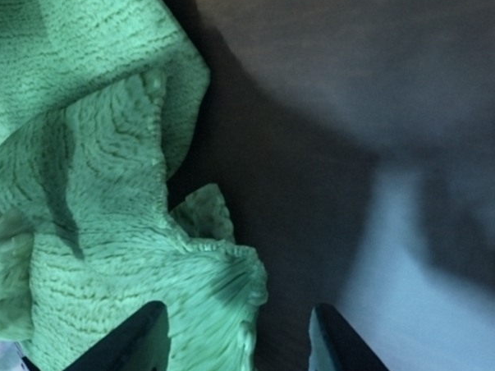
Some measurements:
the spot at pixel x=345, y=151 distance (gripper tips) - 54 mm
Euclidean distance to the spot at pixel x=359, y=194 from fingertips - 47 mm
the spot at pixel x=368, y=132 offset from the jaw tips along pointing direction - 32 mm
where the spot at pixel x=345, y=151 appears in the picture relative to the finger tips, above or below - above
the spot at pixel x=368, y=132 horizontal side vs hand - right
